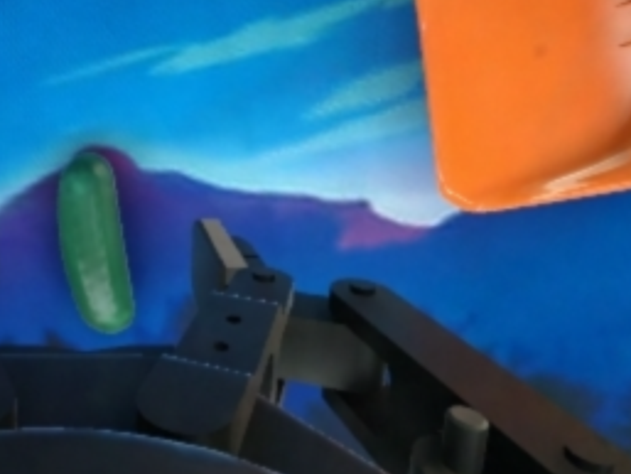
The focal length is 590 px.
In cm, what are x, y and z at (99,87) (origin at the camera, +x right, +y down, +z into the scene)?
(-8.7, -6.0, 21.8)

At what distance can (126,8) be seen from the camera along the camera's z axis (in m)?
0.211

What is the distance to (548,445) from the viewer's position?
94 millimetres

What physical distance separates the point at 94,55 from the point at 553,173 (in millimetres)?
167

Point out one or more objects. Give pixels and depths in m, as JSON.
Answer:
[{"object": "orange-green shovel", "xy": [519, 47], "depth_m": 0.220}, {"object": "green cucumber", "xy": [84, 180], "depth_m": 0.209}]

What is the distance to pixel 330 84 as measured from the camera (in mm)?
238

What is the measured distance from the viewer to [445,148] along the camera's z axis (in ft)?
0.705

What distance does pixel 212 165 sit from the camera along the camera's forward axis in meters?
0.239

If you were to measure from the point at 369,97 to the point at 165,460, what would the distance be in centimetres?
21.7

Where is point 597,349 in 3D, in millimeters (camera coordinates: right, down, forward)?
(97, 39, 296)

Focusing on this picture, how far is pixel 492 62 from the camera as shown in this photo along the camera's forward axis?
0.708 ft

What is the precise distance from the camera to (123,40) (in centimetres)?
21.5

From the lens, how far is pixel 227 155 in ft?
0.784
